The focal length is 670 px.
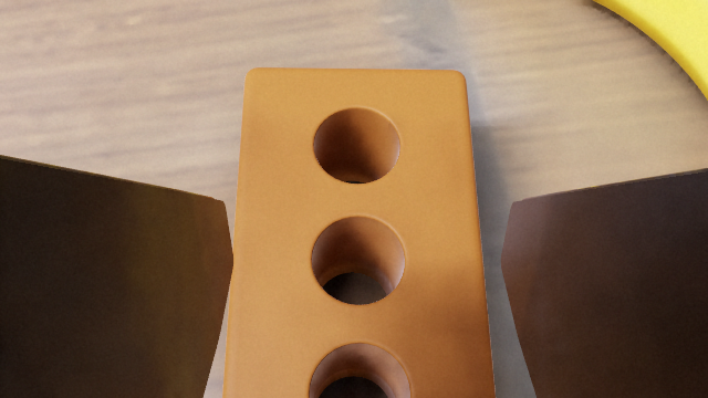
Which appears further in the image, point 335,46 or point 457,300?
point 335,46

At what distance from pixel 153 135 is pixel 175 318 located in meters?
0.142

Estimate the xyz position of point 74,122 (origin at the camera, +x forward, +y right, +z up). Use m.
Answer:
(0.200, -0.084, 0.023)

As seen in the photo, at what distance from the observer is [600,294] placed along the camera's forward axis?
0.195 ft

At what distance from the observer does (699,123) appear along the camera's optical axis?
208 mm

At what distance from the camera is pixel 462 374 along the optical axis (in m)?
0.133

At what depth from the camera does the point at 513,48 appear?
0.217 m

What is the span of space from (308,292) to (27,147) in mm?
109

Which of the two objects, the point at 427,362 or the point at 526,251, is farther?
the point at 427,362

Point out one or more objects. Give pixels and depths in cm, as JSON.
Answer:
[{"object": "orange brick block", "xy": [381, 118], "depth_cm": 15.9}]

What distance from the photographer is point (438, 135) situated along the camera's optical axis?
156 mm

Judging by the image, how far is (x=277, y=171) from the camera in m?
0.150

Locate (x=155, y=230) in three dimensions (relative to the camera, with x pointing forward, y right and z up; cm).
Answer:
(6.0, -1.8, -0.3)

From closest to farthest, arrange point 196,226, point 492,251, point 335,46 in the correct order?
point 196,226 < point 492,251 < point 335,46

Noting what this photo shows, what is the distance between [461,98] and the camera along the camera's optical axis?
160 millimetres

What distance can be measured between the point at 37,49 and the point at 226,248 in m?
0.155

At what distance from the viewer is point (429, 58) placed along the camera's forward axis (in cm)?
21.4
